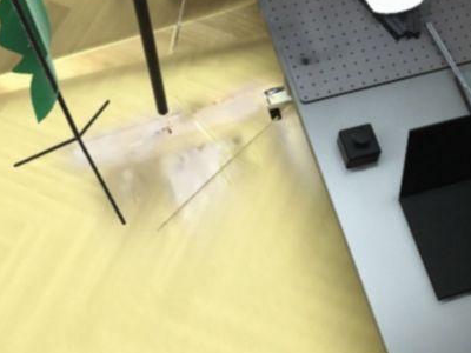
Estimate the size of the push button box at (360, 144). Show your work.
Physical size ≈ 9.5 cm
Opposite edges: (339, 151), (377, 140)
Size in the image = √((377 - 339)² + (151 - 140)²) = 40 px
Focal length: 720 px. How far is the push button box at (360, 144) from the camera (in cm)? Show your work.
Depth = focal length × physical size / size in the image = 720 × 9.5 / 40 = 171.0 cm
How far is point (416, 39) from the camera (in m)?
1.827
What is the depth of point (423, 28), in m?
1.841
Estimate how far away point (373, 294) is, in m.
1.562
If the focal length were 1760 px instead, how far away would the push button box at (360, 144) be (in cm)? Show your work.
Depth = focal length × physical size / size in the image = 1760 × 9.5 / 40 = 418.0 cm
